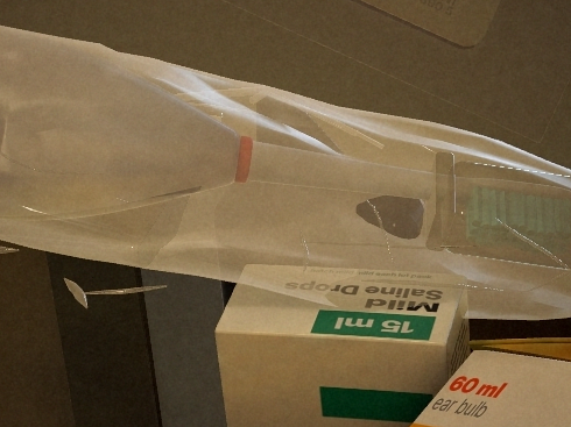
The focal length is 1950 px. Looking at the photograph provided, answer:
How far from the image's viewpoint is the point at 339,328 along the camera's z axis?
37.2 centimetres

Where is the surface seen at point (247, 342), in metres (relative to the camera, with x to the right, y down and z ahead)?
(-0.007, 0.025, 0.375)

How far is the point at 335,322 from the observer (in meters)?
0.373

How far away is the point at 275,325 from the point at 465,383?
4.0cm

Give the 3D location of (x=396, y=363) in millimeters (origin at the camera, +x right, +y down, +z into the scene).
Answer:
(21, 29, 370)

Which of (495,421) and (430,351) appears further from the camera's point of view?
(430,351)

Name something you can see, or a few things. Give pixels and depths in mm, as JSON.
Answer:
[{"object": "translucent plastic bag", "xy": [359, 239], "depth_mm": 380}]

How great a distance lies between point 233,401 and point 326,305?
0.027 meters

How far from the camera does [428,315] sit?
373mm

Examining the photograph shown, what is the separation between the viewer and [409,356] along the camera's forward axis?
0.369 meters

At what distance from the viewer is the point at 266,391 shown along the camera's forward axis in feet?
1.247

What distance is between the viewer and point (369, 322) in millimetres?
373

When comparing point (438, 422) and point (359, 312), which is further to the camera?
point (359, 312)

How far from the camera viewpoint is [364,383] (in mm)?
374

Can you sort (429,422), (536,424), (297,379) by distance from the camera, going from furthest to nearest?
(297,379) > (429,422) > (536,424)

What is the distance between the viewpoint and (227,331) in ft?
1.228
